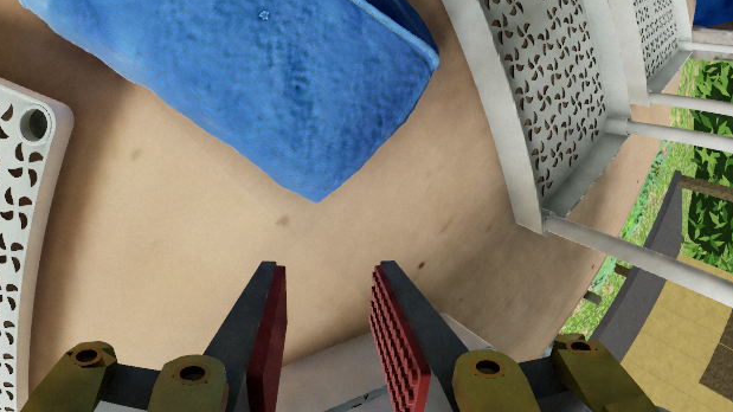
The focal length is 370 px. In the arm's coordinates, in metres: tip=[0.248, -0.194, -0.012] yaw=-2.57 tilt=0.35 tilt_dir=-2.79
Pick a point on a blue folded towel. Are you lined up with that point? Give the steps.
Blue folded towel: at (255, 51)
Spot straight below the gripper: (272, 225)
Error right in the image ≈ -0.013 m
Error up in the image ≈ 0.079 m
Image right, in the arm's axes = (cos(yaw), sin(yaw)) = (cos(-2.57), sin(-2.57)) = (-0.841, -0.541)
Image up, in the arm's axes = (-sin(yaw), cos(yaw)) = (0.541, -0.841)
Move = error right × image right + error up × image up = -0.013 × (-0.841, -0.541) + 0.079 × (0.541, -0.841) = (0.054, -0.059) m
New position = tip + move = (0.248, -0.194) + (0.054, -0.059) = (0.302, -0.253) m
Distance to move = √(0.054² + (-0.059)²) = 0.080 m
Lined up (within 0.02 m)? 0.080 ≥ 0.02, so no
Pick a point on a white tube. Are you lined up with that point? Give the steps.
White tube: at (657, 266)
Spot straight below the gripper: (272, 225)
Error right in the image ≈ 0.181 m
Error up in the image ≈ -0.016 m
Image right, in the arm's axes = (cos(yaw), sin(yaw)) = (cos(-2.57), sin(-2.57)) = (-0.841, -0.541)
Image up, in the arm's axes = (-sin(yaw), cos(yaw)) = (0.541, -0.841)
Move = error right × image right + error up × image up = 0.181 × (-0.841, -0.541) + (-0.016) × (0.541, -0.841) = (-0.161, -0.084) m
New position = tip + move = (0.248, -0.194) + (-0.161, -0.084) = (0.087, -0.278) m
Distance to move = √((-0.161)² + (-0.084)²) = 0.182 m
Lined up (within 0.02 m)? 0.182 ≥ 0.02, so no
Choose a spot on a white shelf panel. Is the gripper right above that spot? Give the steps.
White shelf panel: at (51, 136)
Spot straight below the gripper: (272, 225)
Error right in the image ≈ -0.093 m
Error up in the image ≈ 0.053 m
Image right, in the arm's axes = (cos(yaw), sin(yaw)) = (cos(-2.57), sin(-2.57)) = (-0.841, -0.541)
Image up, in the arm's axes = (-sin(yaw), cos(yaw)) = (0.541, -0.841)
Move = error right × image right + error up × image up = -0.093 × (-0.841, -0.541) + 0.053 × (0.541, -0.841) = (0.107, 0.006) m
New position = tip + move = (0.248, -0.194) + (0.107, 0.006) = (0.355, -0.188) m
Distance to move = √(0.107² + 0.006²) = 0.107 m
Lined up (within 0.02 m)? 0.107 ≥ 0.02, so no
